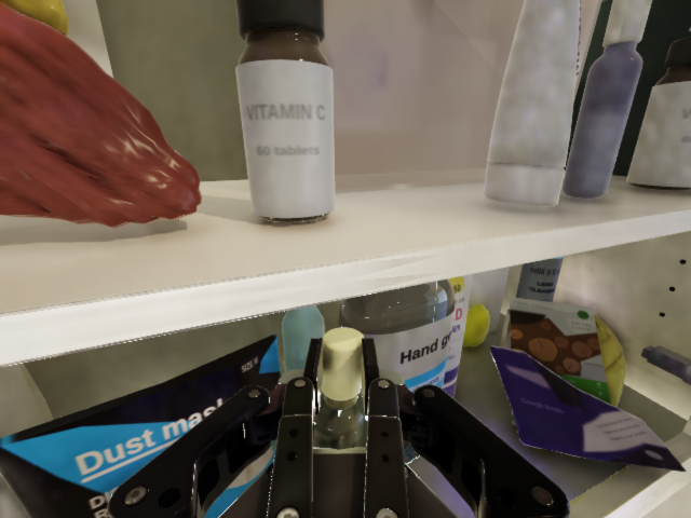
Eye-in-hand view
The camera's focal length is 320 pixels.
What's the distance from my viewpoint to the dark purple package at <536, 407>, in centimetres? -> 31.8 centimetres
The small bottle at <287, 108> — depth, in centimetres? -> 13.7 centimetres
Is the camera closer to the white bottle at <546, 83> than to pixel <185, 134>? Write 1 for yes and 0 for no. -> 1
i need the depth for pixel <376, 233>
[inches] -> 5.7 inches
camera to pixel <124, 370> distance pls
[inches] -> 14.5 inches
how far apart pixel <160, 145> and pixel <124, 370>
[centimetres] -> 34.2 centimetres
